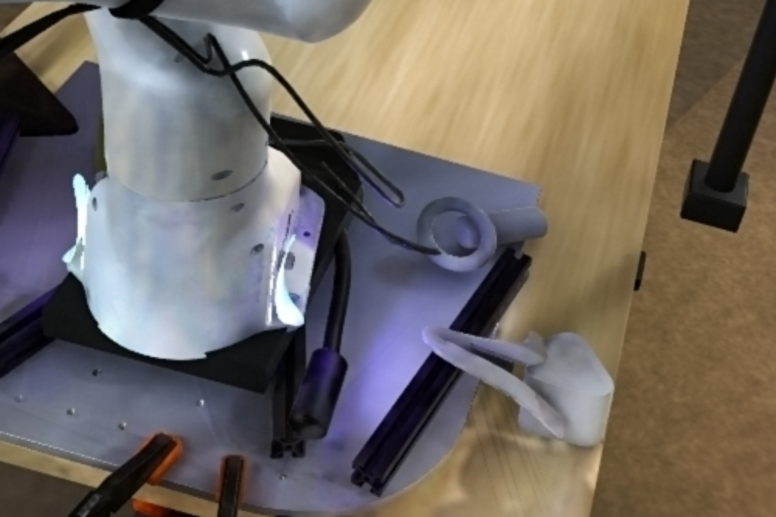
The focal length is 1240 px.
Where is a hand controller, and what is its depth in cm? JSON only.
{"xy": [475, 222], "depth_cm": 110.9}
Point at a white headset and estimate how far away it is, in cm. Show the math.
Pixel: (559, 402)
Edge pixels: (442, 358), (611, 397)
Span in pixels = sqrt((611 - 442)^2 + (397 - 358)^2) = 173 px
Physical span: about 13.3 cm
Distance from the camera = focal length * physical span / span in pixels = 1240 * 13.3 / 173 = 95.3 cm
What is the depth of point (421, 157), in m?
1.223
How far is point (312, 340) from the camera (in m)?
1.008
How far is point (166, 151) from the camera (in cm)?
81.1
